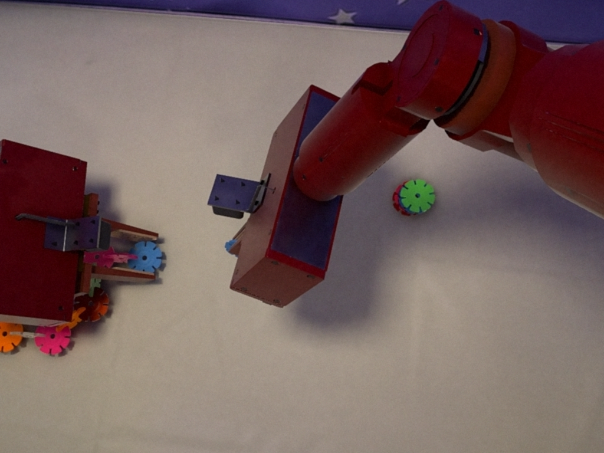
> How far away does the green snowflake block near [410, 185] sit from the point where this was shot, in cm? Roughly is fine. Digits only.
68
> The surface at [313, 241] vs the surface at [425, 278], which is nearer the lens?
surface at [313, 241]
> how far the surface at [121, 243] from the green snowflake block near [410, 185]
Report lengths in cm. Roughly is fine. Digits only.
29
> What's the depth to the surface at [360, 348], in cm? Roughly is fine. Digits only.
65
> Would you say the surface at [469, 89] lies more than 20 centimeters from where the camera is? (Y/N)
Y
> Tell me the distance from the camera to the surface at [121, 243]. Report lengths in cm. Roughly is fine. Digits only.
68
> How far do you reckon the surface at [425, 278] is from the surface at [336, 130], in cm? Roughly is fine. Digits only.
30
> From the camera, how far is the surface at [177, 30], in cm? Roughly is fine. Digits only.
75
